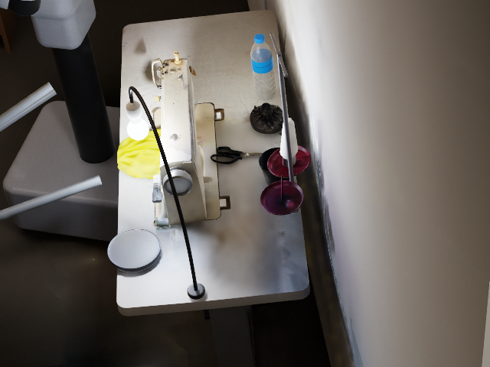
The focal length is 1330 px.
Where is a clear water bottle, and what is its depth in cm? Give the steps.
Position in the image: (262, 60)
Edge pixels: (252, 71), (273, 69)
Size in pixels = √((273 − 252)² + (71 − 69)²) = 21 px
Actual size ≈ 6.1 cm
Depth = focal length × actual size ÷ size in pixels = 1330 × 6.1 ÷ 21 = 386.3 cm
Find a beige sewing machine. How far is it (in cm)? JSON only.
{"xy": [191, 154], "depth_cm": 356.4}
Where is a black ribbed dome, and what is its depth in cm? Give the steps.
Position in the image: (262, 114)
Edge pixels: (266, 102), (266, 133)
Size in pixels = 133 − 102 = 31 px
Actual size ≈ 9.4 cm
Depth = focal length × actual size ÷ size in pixels = 1330 × 9.4 ÷ 31 = 403.3 cm
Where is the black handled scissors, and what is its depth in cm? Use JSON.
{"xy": [236, 155], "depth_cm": 385.1}
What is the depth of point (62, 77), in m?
4.369
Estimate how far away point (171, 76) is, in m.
3.788
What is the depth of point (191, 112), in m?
3.689
